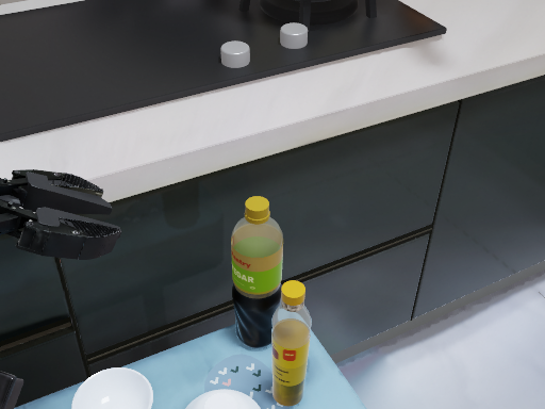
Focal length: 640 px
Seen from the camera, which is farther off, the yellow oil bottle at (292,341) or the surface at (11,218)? The yellow oil bottle at (292,341)
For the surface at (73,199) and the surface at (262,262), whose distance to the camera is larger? The surface at (262,262)
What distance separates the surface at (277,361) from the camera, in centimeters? 78 cm
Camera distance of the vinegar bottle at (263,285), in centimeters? 82 cm
